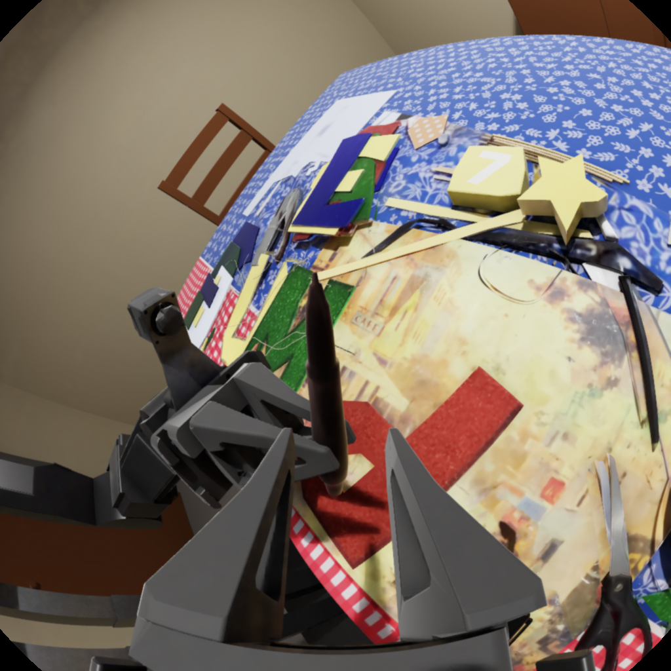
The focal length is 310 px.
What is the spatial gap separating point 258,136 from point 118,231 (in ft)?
3.399

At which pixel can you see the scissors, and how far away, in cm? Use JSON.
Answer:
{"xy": [609, 500], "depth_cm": 11.7}

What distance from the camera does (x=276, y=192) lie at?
22.83 inches

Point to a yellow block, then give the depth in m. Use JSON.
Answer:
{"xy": [492, 187], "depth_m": 0.240}

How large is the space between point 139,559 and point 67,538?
1.378 ft

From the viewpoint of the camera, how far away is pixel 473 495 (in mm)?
185

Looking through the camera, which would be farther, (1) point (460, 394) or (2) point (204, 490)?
(1) point (460, 394)

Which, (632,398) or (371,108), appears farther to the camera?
(371,108)

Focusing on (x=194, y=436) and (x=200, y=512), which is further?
(x=200, y=512)

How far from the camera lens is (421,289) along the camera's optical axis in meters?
0.278

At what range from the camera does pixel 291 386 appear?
0.332 metres

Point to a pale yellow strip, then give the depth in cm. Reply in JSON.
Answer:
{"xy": [481, 227], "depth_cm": 25.2}

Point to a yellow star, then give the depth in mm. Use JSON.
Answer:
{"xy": [575, 196], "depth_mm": 176}

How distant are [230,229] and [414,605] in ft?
2.420

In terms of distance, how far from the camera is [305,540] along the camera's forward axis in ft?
0.851

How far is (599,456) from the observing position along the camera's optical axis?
0.451 ft

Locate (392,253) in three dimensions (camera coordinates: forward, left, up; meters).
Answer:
(0.312, -0.060, 0.086)

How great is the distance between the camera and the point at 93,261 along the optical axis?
138.5 cm

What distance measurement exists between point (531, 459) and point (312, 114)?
858 mm

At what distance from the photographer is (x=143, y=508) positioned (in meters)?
0.312

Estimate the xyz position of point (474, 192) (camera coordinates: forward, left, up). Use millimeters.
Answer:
(252, -133, 137)
